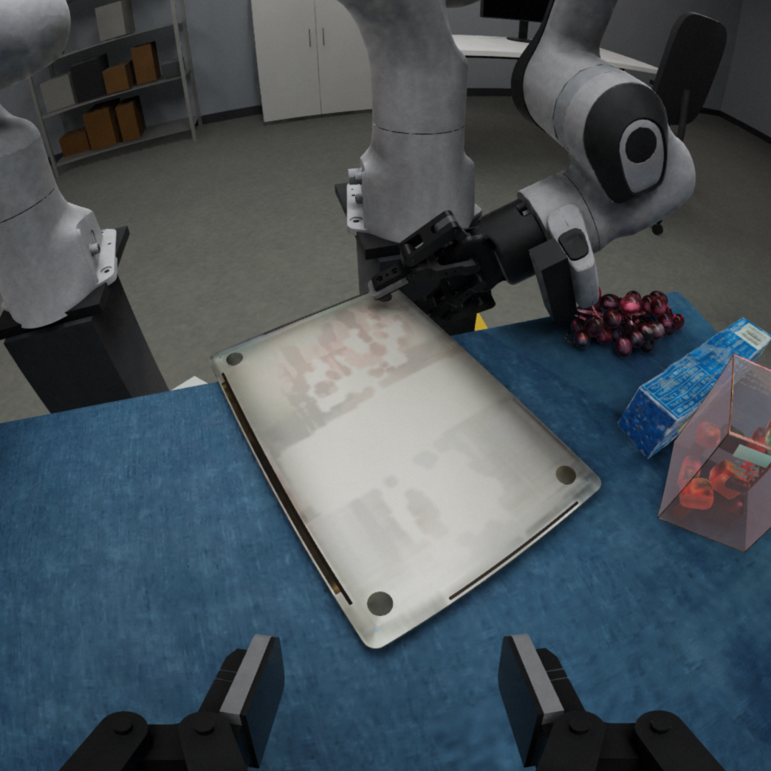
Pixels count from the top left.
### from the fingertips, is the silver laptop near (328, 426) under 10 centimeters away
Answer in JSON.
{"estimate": false}

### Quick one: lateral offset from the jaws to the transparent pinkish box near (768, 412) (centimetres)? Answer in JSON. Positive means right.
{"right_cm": 25}

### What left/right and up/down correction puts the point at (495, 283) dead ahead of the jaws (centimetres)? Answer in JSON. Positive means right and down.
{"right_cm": 11, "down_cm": -15}

